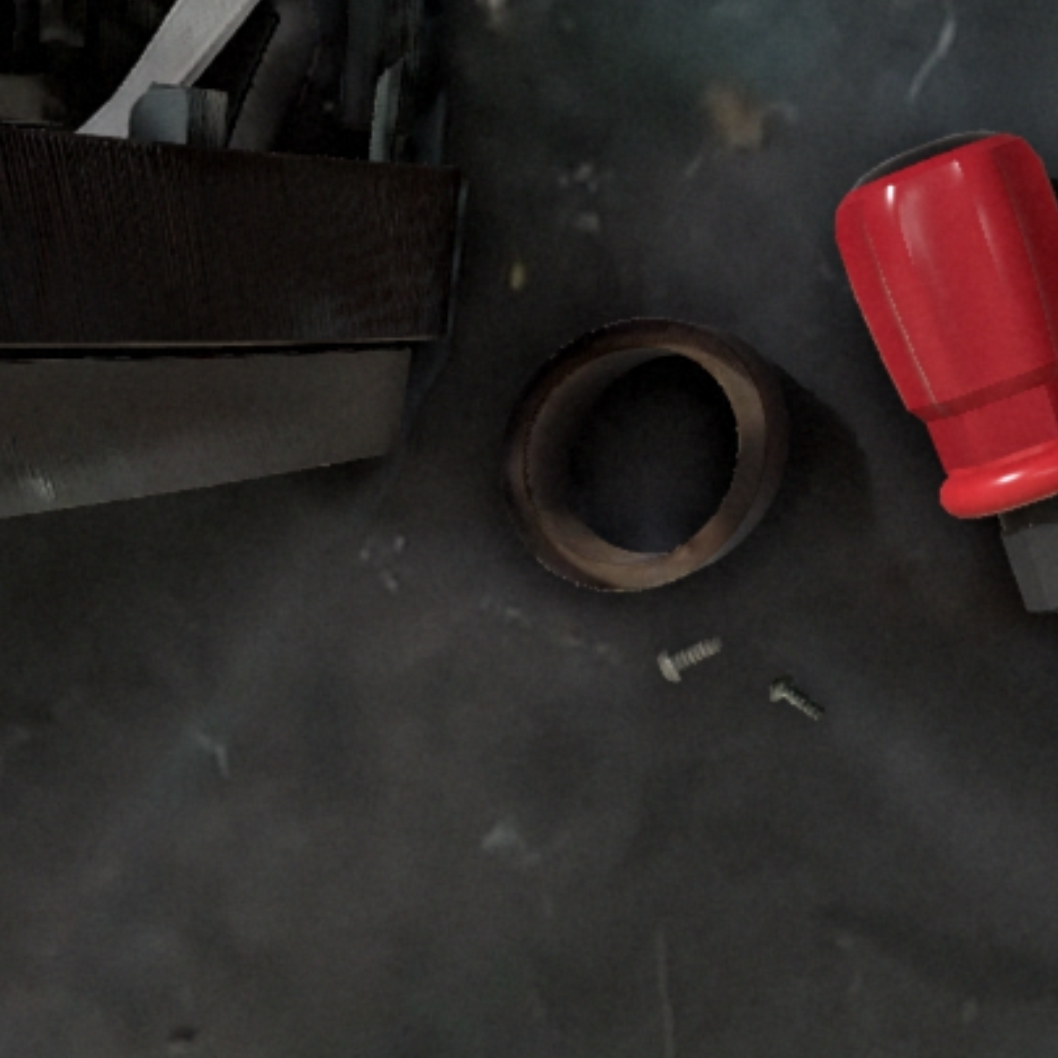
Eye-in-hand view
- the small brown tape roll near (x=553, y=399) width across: 4.3cm
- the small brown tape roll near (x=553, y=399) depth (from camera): 33.3cm
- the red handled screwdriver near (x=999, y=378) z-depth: 31.1cm
